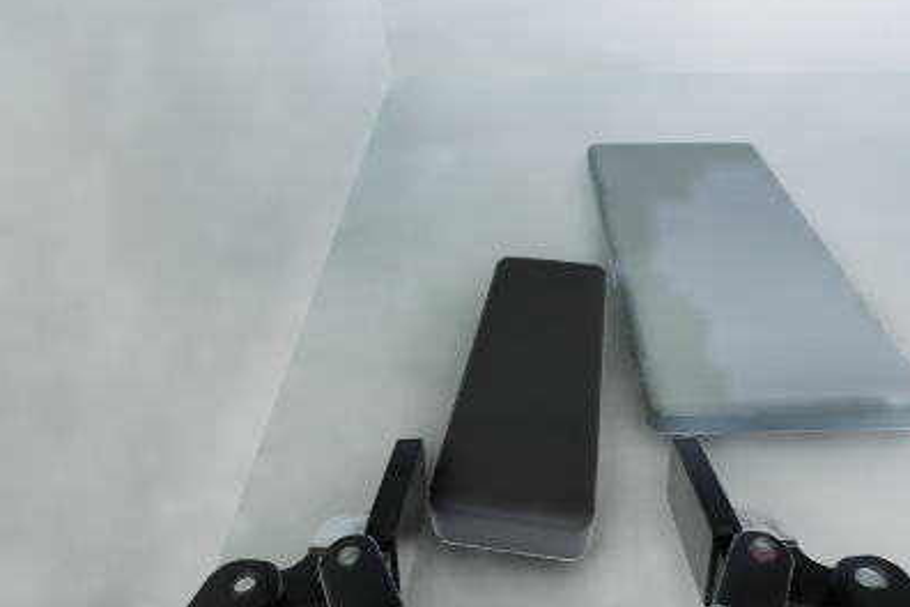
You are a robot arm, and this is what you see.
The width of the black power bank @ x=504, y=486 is 1.7 inches.
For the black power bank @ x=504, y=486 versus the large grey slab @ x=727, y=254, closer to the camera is the black power bank.
